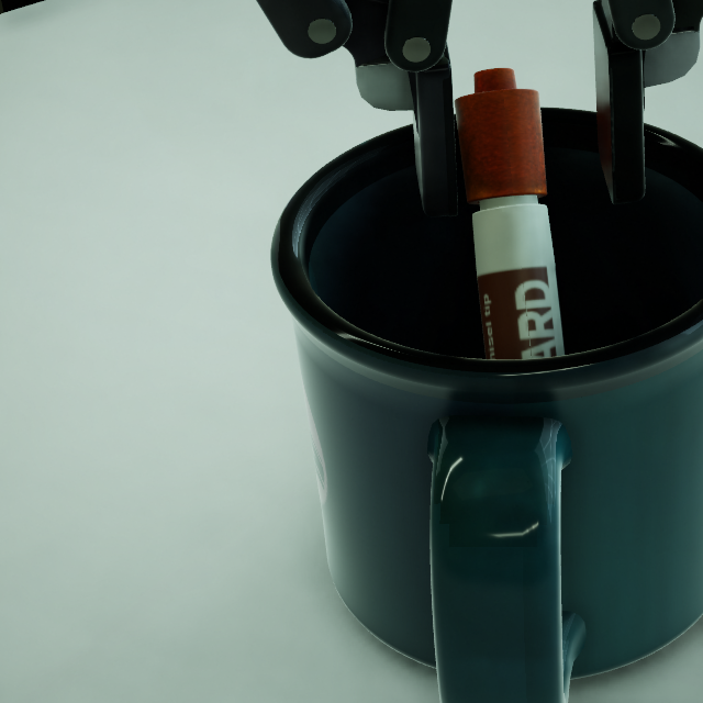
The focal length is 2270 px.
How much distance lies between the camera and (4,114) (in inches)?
28.79

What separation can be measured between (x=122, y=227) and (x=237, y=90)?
8.2 cm

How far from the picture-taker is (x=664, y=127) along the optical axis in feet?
2.273

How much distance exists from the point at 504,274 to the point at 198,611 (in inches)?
4.35

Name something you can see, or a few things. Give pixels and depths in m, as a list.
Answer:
- marker [509, 263]: 0.502 m

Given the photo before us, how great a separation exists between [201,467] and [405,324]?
7.2cm

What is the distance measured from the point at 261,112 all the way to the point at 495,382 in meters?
0.291

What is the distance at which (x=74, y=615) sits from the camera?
21.19 inches

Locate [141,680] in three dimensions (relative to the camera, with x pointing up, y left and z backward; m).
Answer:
(-0.075, 0.048, -0.519)

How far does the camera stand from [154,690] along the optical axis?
20.31 inches

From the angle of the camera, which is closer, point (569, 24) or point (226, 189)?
point (226, 189)

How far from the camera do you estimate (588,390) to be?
45.0 cm

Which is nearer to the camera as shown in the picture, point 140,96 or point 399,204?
point 399,204

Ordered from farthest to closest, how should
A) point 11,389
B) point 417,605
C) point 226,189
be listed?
point 226,189 → point 11,389 → point 417,605

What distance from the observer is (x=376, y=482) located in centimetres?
48.3

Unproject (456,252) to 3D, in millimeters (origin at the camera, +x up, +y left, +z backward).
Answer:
(24, -25, -540)

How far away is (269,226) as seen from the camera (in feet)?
2.186

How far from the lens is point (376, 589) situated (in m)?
0.507
